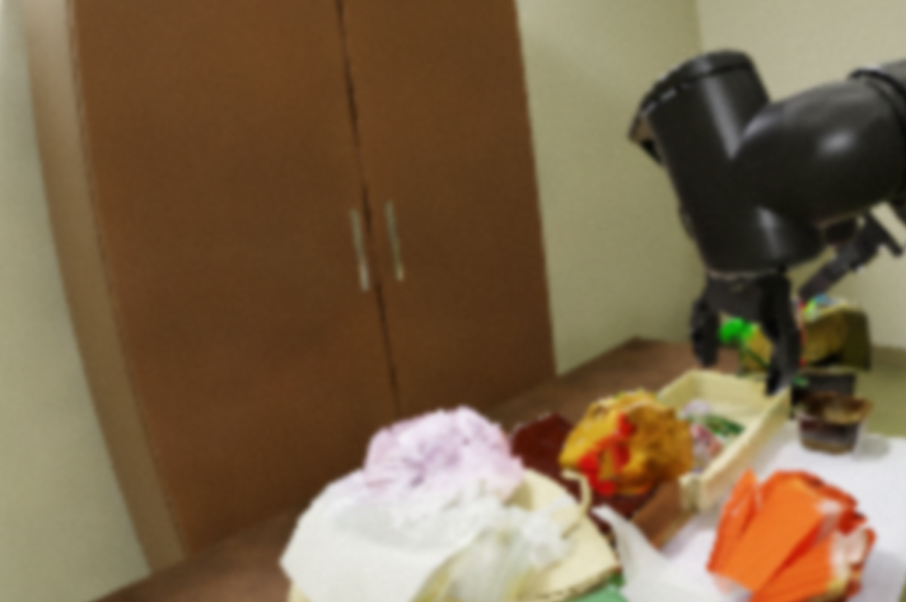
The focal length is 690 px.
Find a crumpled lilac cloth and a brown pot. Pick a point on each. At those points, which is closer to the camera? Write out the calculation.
Crumpled lilac cloth: at (449, 474), depth ~ 76.7 cm
Brown pot: at (827, 428), depth ~ 101.4 cm
Depths: 76.7 < 101.4
Answer: crumpled lilac cloth
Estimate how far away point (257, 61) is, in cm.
104.6
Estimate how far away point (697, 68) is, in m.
0.345
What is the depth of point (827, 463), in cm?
100.8
